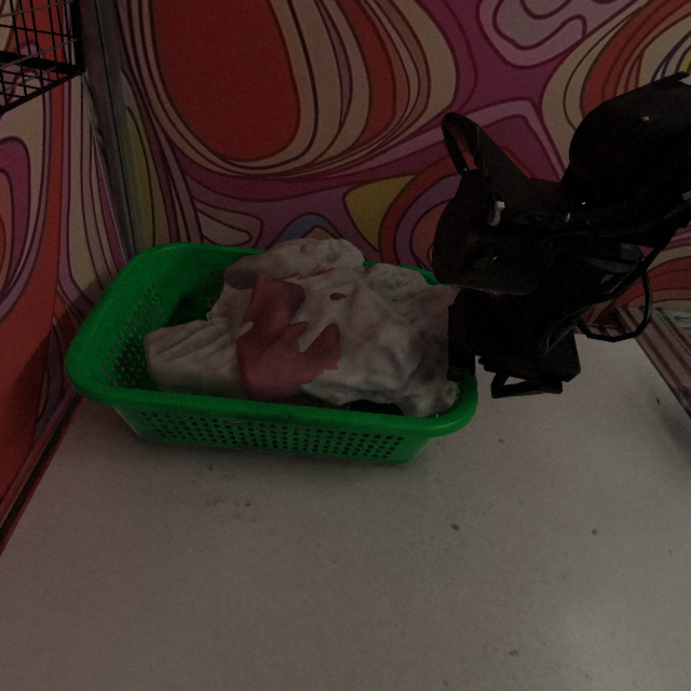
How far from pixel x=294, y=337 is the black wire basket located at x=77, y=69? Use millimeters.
Around 288 mm
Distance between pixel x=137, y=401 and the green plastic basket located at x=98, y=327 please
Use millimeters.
Around 110 mm
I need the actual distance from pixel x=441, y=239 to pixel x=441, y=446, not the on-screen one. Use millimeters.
Around 268 mm
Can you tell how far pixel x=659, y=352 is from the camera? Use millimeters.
Around 736 mm
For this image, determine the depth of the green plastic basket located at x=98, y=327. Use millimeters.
Around 486 mm
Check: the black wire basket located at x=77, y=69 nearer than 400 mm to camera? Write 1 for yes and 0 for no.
1
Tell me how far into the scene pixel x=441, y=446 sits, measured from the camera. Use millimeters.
Around 552 mm
